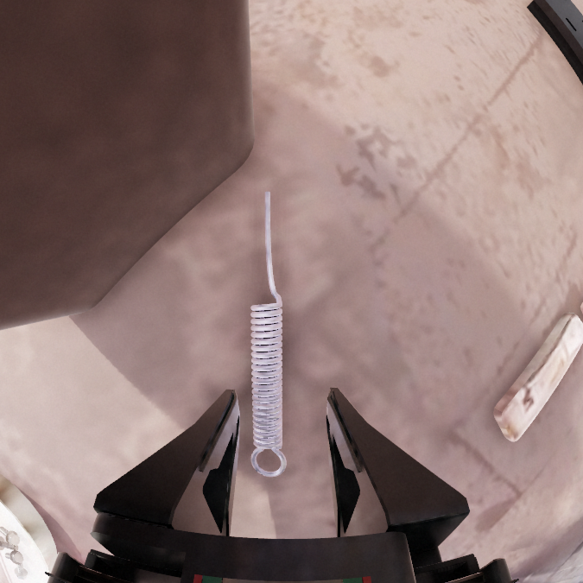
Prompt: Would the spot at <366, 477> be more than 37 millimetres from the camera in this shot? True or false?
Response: True.

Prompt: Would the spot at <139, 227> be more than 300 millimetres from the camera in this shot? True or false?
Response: False.

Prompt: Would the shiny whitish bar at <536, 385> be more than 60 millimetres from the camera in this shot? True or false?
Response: True.

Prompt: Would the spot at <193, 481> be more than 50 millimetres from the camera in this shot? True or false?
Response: True.

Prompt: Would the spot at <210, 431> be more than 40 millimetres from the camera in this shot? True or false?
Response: True.

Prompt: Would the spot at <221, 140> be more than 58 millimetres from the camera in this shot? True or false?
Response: True.

